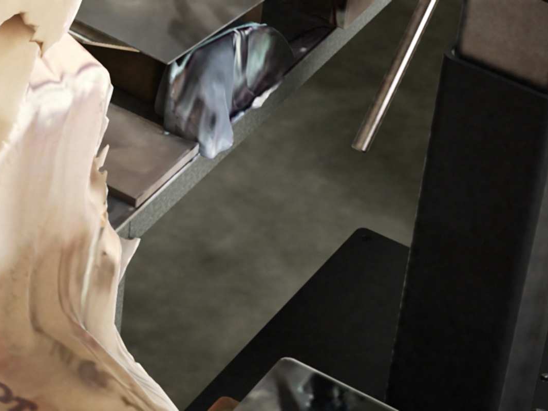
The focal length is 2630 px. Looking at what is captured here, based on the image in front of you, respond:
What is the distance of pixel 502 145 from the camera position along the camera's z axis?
2.78 m

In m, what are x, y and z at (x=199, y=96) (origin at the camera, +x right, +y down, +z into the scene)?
(-0.082, -0.118, 2.866)

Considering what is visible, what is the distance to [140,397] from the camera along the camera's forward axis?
249.6cm

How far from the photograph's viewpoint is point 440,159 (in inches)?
111.71

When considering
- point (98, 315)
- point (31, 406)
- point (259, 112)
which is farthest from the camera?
point (259, 112)

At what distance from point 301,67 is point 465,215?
316 mm

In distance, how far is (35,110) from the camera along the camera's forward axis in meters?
2.48

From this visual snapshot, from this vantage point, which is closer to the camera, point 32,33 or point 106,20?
point 32,33

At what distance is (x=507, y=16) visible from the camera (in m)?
2.70

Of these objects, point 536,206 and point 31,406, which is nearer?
point 31,406

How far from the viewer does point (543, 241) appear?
288.3 centimetres

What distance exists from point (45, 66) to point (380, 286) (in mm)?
947

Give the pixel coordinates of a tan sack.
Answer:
[32,208]

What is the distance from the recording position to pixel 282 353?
3236mm

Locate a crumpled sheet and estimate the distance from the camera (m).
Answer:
[207, 76], 2.866 m

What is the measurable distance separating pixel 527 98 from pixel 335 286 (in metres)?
0.67

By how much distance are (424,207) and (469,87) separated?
0.585ft

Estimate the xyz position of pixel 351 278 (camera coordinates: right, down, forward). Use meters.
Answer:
(0.099, 0.093, 3.359)

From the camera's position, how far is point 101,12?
2901mm
